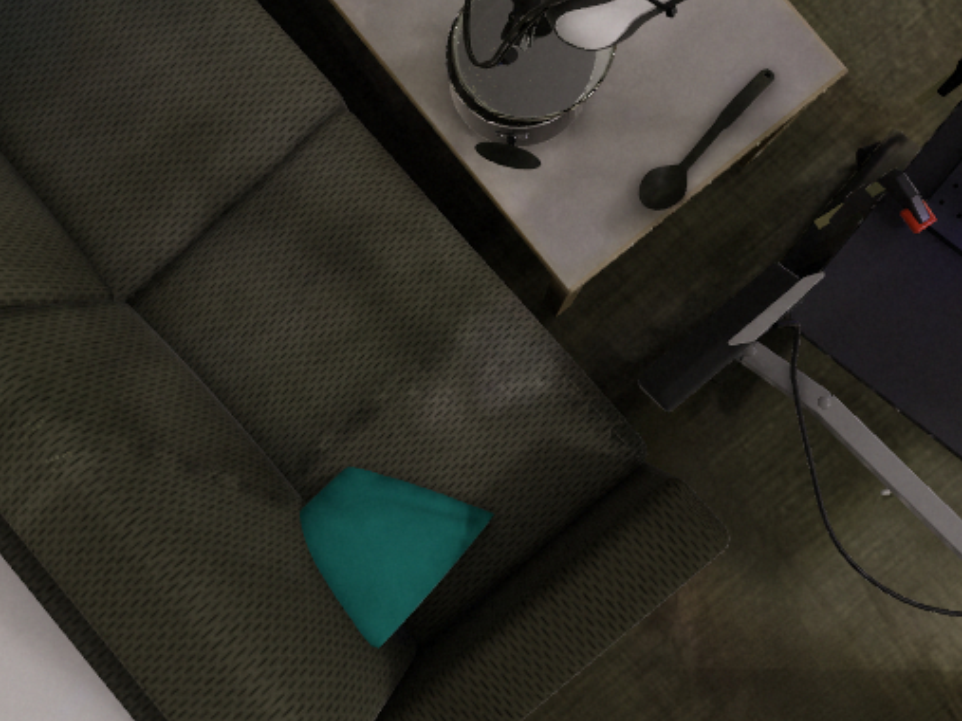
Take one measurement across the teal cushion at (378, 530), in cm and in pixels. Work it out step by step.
Physical size ~ 23.4 cm
Endpoints: (328, 483), (437, 584)
Size in pixels = sqrt((437 - 328)**2 + (584 - 483)**2) = 149 px
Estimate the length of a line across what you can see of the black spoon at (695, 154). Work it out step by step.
Physical size ~ 29.0 cm
Endpoints: (645, 205), (774, 76)
Size in pixels = sqrt((774 - 645)**2 + (205 - 76)**2) = 182 px
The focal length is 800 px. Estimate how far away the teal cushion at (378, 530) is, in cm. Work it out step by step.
Distance = focal length * physical size / size in pixels = 800 * 23.4 / 149 = 125.6 cm
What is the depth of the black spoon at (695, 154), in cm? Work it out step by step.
Distance = focal length * physical size / size in pixels = 800 * 29.0 / 182 = 127.5 cm
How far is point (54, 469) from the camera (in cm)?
101.1
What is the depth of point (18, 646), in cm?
98.8
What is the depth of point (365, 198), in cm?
132.0
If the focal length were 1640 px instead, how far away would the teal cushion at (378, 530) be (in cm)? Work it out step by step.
Distance = focal length * physical size / size in pixels = 1640 * 23.4 / 149 = 257.6 cm
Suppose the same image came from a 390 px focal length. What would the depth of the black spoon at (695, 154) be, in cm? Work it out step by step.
Distance = focal length * physical size / size in pixels = 390 * 29.0 / 182 = 62.1 cm
